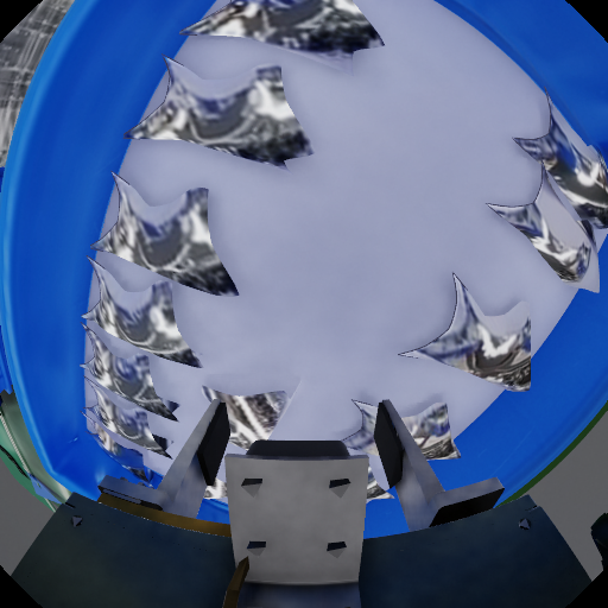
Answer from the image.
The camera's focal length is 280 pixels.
- the surface at (216, 504)/the surface at (4, 239) closer to camera: surface at (4, 239)
- the surface at (172, 244) depth value (millimetres): 133
- farther item, the surface at (225, 10) vs the surface at (118, 328): surface at (118, 328)
- the surface at (109, 477) depth (millimetres): 66
- depth at the surface at (176, 487) (millimetres): 76
- estimated 3D distance, the surface at (4, 239) to the surface at (172, 244) (millimetres): 100
